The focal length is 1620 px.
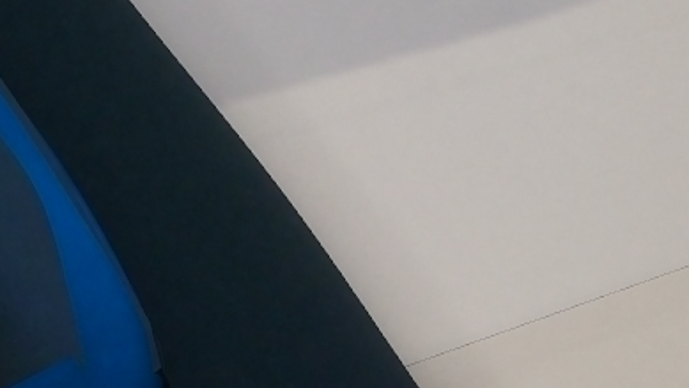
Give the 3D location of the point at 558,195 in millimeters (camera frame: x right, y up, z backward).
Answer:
(29, 0, -217)

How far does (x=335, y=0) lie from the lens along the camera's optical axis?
24.3cm

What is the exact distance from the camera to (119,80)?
19.5cm

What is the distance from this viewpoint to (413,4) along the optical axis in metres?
0.24

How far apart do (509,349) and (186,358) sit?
0.157 feet

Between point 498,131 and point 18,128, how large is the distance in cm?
8.6

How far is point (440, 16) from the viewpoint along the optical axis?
243mm

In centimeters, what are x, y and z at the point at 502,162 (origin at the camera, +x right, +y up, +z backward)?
(2.1, 0.4, -22.0)

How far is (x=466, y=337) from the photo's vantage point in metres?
0.20

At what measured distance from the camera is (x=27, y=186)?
0.15m

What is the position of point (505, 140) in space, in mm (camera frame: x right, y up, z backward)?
(22, 7, -224)

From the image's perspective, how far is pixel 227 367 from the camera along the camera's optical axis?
0.543 ft

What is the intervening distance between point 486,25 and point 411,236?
0.05m

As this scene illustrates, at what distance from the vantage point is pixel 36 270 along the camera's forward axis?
14.6cm

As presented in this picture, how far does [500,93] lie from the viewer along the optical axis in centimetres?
23.1
